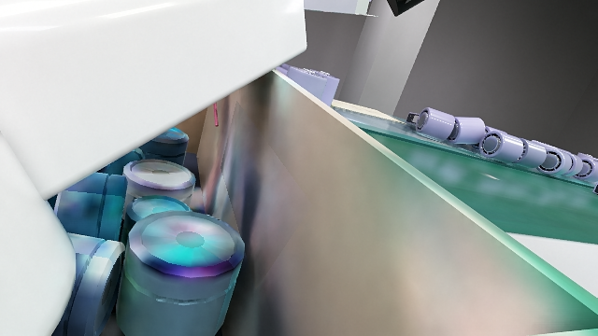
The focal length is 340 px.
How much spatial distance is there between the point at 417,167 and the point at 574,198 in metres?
0.374

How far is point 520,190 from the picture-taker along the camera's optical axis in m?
0.495

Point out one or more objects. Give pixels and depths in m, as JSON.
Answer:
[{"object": "fan", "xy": [429, 125], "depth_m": 0.694}, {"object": "teal cylinder", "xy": [205, 259], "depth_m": 0.079}]

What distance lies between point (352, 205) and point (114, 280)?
0.060 m

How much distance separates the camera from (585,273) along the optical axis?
24.4 centimetres

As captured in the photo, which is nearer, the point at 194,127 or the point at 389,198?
the point at 389,198

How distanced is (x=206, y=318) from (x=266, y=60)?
75 millimetres

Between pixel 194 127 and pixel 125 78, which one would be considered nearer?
pixel 125 78

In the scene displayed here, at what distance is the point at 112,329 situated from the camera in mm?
86

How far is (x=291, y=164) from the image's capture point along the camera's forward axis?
91 mm

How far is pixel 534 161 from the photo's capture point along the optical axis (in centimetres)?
72.1

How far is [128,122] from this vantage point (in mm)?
67

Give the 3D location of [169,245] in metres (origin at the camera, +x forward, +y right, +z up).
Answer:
(0.079, -0.030, -0.018)

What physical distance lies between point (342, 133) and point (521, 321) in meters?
0.046

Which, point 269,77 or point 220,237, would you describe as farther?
point 269,77

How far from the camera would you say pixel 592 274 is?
0.812 feet

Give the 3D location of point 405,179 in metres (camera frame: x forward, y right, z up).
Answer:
(0.055, 0.017, -0.002)

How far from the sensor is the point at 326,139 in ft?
0.254
